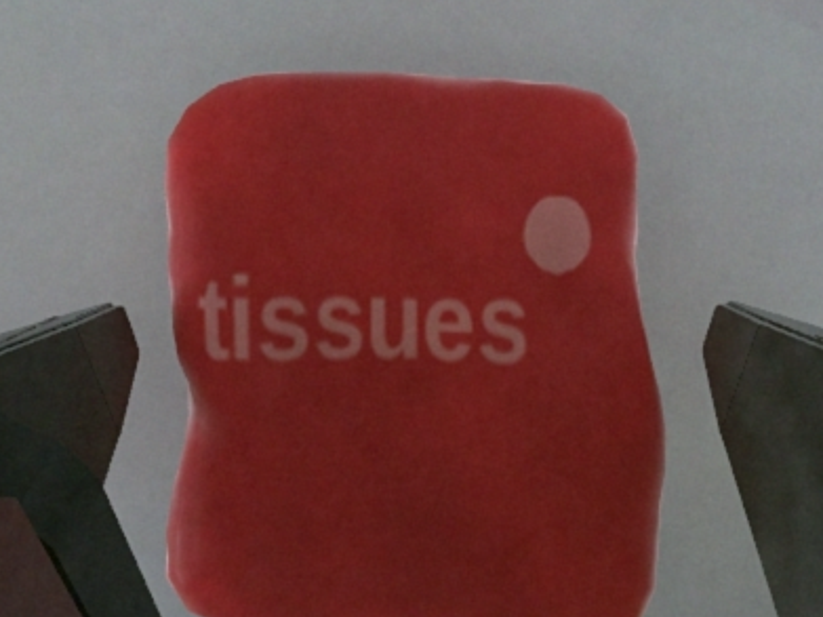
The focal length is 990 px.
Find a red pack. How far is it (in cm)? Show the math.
Position in the image: (485, 283)
Edges: (181, 366), (652, 364)
Apparent size = sqrt((652 - 181)**2 + (366 - 364)**2) = 471 px
Real size ~ 6.7 cm
Depth = focal length * real size / apparent size = 990 * 6.7 / 471 = 14.1 cm
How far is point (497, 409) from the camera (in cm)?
13.7
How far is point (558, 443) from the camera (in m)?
0.14
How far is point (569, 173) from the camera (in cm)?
14.1
